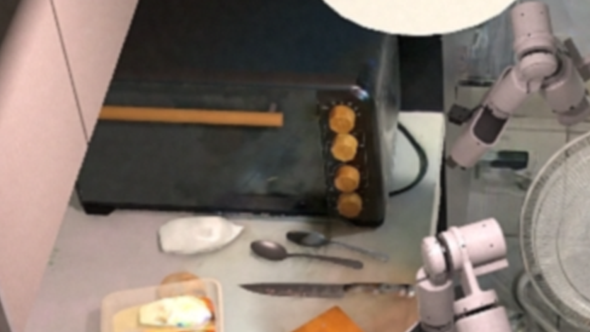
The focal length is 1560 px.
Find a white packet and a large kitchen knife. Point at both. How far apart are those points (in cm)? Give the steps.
White packet: at (176, 240), depth ≈ 271.7 cm
Large kitchen knife: at (391, 290), depth ≈ 265.3 cm
Offset in the image plane ≈ 38.6 cm
Depth offset = 271.7 - 265.3 = 6.4 cm
Total distance = √(offset in the image plane² + depth offset²) = √(38.6² + 6.4²) = 39.1 cm
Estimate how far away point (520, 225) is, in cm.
350.4
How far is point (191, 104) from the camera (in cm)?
258.6
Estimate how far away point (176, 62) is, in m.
2.575
